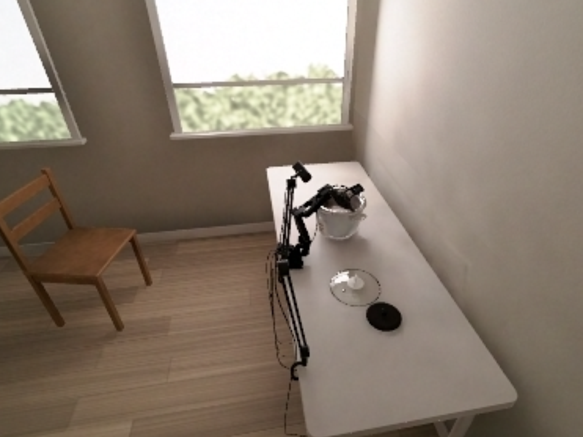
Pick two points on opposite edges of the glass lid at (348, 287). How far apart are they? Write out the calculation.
True span ≈ 19.1 cm
Opposite edges: (330, 287), (379, 287)
Span in the image = 379 − 330 = 49 px
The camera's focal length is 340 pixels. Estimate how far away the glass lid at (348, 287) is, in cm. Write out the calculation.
Depth = focal length × true span / span in the image = 340 × 19.1 / 49 = 132.5 cm
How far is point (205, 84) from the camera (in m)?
2.124
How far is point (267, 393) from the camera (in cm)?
170.4
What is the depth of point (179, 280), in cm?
235.7
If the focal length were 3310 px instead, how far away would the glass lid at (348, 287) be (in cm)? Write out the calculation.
Depth = focal length × true span / span in the image = 3310 × 19.1 / 49 = 1290.2 cm
